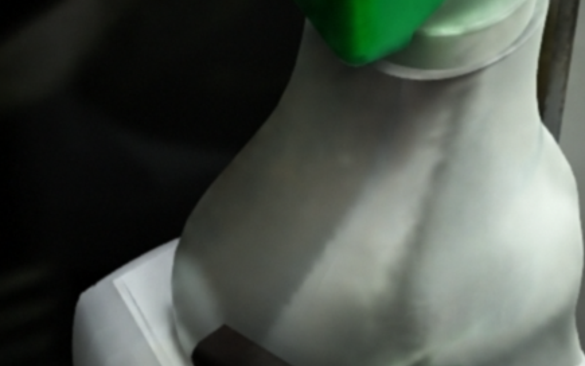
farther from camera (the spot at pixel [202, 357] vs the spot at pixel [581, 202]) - the spot at pixel [581, 202]
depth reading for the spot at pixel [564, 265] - 245 mm
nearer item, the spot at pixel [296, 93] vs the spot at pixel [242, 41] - the spot at pixel [296, 93]
